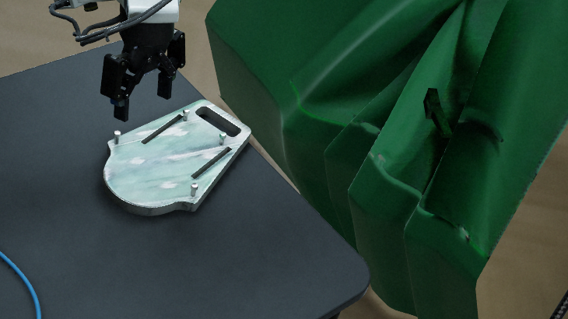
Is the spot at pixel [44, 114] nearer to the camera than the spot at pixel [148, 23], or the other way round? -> the spot at pixel [148, 23]
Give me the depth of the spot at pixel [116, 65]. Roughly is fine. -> about 1.2m
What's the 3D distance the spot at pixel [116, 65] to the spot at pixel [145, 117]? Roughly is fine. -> about 0.4m
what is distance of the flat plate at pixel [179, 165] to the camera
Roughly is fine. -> about 1.5m
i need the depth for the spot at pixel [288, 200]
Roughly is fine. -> about 1.5m
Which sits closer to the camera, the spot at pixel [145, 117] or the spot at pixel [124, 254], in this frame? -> the spot at pixel [124, 254]
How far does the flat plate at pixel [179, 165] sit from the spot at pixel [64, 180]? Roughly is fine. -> about 0.2m
